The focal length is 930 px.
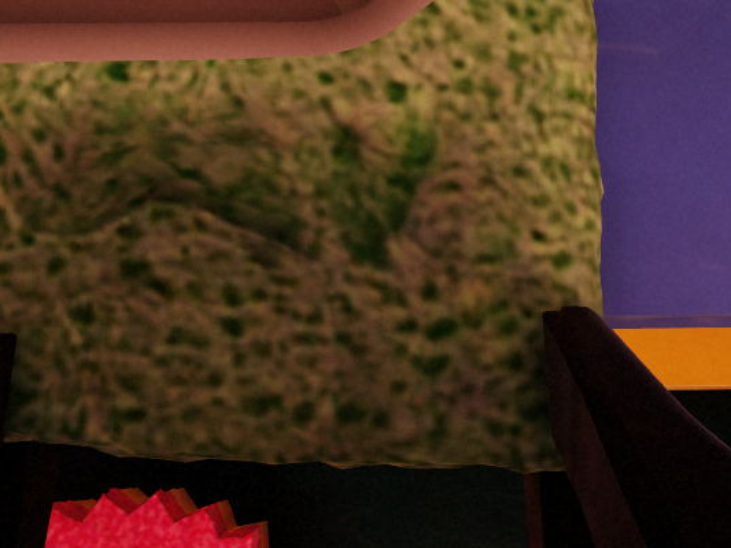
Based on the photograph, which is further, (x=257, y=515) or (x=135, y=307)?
(x=257, y=515)

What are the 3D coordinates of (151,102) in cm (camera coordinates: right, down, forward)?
(-2.4, -1.9, 10.3)

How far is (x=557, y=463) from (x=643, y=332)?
0.188 meters

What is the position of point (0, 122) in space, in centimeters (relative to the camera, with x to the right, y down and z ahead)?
(-4.0, -1.7, 10.2)

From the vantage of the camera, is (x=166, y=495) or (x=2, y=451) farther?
(x=166, y=495)

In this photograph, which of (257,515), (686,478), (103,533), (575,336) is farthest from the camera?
(257,515)

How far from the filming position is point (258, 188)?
0.332 feet

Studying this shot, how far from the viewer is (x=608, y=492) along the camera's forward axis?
0.071 meters

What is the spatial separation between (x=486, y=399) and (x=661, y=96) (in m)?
0.076

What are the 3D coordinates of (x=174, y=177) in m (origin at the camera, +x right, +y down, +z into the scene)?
(-0.021, -0.011, 0.101)

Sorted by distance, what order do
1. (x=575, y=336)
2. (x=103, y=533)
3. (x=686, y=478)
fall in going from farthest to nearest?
(x=103, y=533)
(x=575, y=336)
(x=686, y=478)

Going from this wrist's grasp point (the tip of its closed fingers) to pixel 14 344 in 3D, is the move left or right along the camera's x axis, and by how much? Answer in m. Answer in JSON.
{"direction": "left", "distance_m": 0.026}

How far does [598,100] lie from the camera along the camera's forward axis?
0.149 meters

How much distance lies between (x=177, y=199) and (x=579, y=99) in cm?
4.6

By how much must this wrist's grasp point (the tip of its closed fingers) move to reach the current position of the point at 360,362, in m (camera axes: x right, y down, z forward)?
(0.009, 0.002, -0.015)

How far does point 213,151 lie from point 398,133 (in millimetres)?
20

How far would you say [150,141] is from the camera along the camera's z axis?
0.102 m

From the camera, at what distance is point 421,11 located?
0.106 metres

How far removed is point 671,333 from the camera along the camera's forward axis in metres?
0.273

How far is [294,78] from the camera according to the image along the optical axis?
10.4cm

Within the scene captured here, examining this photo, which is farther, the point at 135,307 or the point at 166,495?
the point at 166,495

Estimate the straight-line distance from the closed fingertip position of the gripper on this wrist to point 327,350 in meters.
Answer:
0.016

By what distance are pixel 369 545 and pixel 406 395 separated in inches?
7.52

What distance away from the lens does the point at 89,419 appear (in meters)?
0.095

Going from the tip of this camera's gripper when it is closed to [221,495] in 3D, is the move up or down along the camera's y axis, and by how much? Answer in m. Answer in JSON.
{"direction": "down", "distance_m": 0.059}

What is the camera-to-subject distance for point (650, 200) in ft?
0.478
